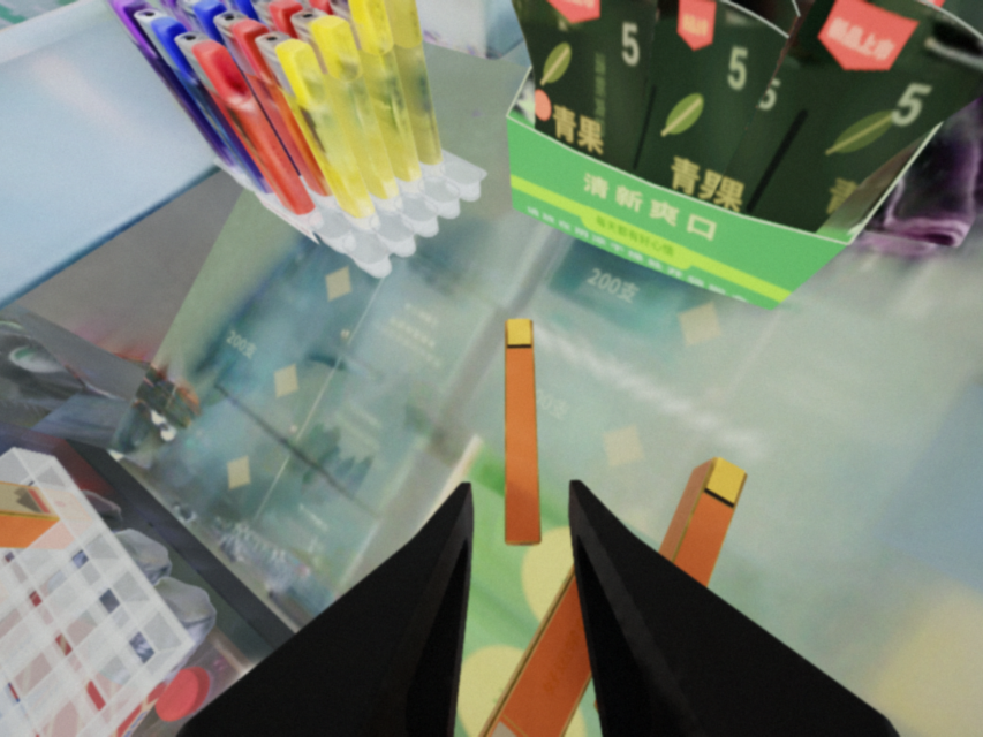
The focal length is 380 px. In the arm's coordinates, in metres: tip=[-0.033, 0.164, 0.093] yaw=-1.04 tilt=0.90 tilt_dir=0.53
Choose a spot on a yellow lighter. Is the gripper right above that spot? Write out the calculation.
Yellow lighter: at (280, 48)
Going straight down, the gripper lands at: (520, 501)
Gap right in the image ≈ -0.079 m
Gap up in the image ≈ 0.140 m
Image right, in the arm's axes = (cos(yaw), sin(yaw)) = (cos(-1.04), sin(-1.04)) = (0.506, -0.862)
Image up, in the arm's axes = (-sin(yaw), cos(yaw)) = (0.862, 0.506)
Move = gap right × image right + gap up × image up = -0.079 × (0.506, -0.862) + 0.140 × (0.862, 0.506) = (0.081, 0.139) m
New position = tip + move = (-0.033, 0.164) + (0.081, 0.139) = (0.048, 0.303) m
Length of the move = √(0.081² + 0.139²) = 0.161 m
Lined up (within 0.02 m)? 0.161 ≥ 0.02, so no
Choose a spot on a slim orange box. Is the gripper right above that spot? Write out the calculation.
Slim orange box: at (524, 410)
Going straight down, the gripper lands at: (520, 501)
Gap right in the image ≈ 0.002 m
Gap up in the image ≈ 0.030 m
Image right, in the arm's axes = (cos(yaw), sin(yaw)) = (cos(-1.04), sin(-1.04)) = (0.506, -0.862)
Image up, in the arm's axes = (-sin(yaw), cos(yaw)) = (0.862, 0.506)
Move = gap right × image right + gap up × image up = 0.002 × (0.506, -0.862) + 0.030 × (0.862, 0.506) = (0.027, 0.013) m
New position = tip + move = (-0.033, 0.164) + (0.027, 0.013) = (-0.006, 0.177) m
Length of the move = √(0.027² + 0.013²) = 0.030 m
Lined up (within 0.02 m)? 0.030 ≥ 0.02, so no
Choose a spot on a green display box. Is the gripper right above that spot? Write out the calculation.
Green display box: at (750, 251)
Going straight down, the gripper lands at: (520, 501)
Gap right in the image ≈ 0.094 m
Gap up in the image ≈ 0.092 m
Image right, in the arm's axes = (cos(yaw), sin(yaw)) = (cos(-1.04), sin(-1.04)) = (0.506, -0.862)
Image up, in the arm's axes = (-sin(yaw), cos(yaw)) = (0.862, 0.506)
Move = gap right × image right + gap up × image up = 0.094 × (0.506, -0.862) + 0.092 × (0.862, 0.506) = (0.127, -0.034) m
New position = tip + move = (-0.033, 0.164) + (0.127, -0.034) = (0.094, 0.130) m
Length of the move = √(0.127² + (-0.034)²) = 0.131 m
Lined up (within 0.02 m)? 0.131 ≥ 0.02, so no
